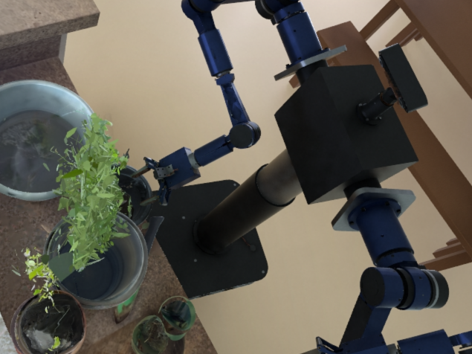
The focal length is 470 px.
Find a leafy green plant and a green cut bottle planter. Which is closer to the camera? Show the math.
Leafy green plant: pixel (94, 216), depth: about 90.4 cm
Green cut bottle planter: pixel (148, 346), depth: about 126.1 cm
Compare the depths: 90.4 < 126.1
Closer: leafy green plant
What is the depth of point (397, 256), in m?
1.047
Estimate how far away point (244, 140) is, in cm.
115.0
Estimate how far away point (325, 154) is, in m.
1.204
